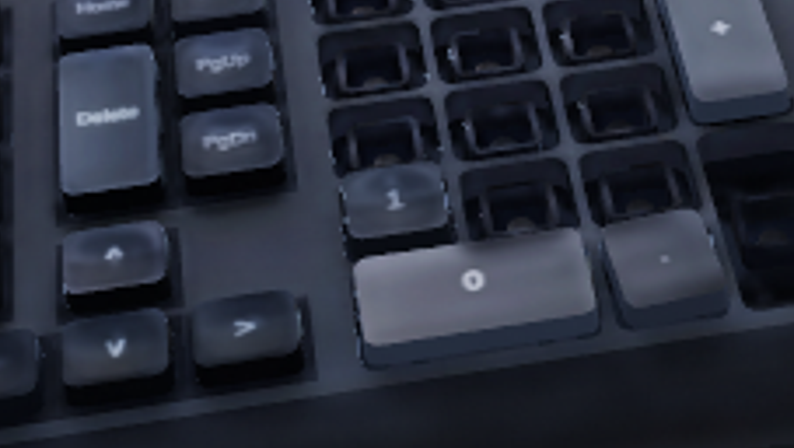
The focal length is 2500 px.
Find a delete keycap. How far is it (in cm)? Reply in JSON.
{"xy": [113, 134], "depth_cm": 39.9}
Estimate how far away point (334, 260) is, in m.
0.382
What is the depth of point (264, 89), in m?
0.406
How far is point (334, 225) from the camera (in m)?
0.387
